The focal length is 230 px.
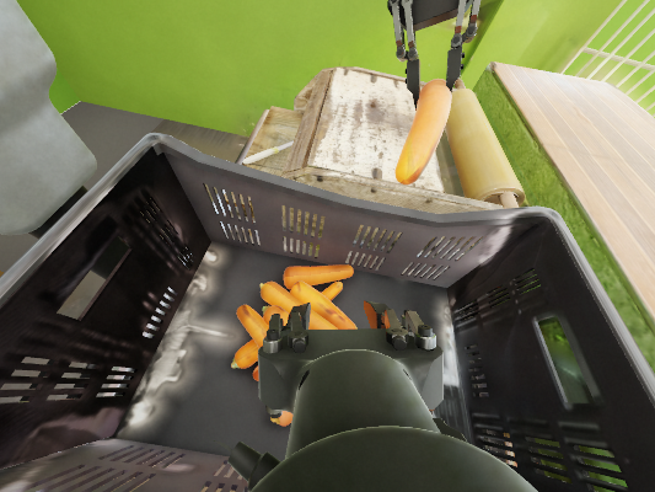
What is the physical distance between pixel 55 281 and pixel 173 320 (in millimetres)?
226

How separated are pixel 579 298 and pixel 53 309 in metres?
0.547

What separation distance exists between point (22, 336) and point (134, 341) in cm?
14.8

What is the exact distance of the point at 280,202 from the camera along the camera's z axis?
14.39 inches

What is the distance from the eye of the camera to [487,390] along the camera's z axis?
0.371 meters

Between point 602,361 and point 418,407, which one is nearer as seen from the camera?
point 418,407

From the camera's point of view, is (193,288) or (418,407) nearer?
(418,407)

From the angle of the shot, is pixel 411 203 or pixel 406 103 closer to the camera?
pixel 411 203

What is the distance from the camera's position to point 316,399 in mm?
69

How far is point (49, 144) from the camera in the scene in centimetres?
36.5

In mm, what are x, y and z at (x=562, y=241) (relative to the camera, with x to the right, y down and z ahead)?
(295, -6, 301)

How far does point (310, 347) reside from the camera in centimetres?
11.7

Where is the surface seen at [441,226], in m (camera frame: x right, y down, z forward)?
(0.176, -0.030, 0.363)

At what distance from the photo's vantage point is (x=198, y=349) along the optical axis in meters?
0.384

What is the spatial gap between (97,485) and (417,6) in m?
0.551

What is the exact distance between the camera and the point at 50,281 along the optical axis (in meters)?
0.197

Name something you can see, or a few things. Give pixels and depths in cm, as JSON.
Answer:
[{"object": "orange carrot", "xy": [299, 287], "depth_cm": 41.1}]

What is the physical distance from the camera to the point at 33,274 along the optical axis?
18.3cm
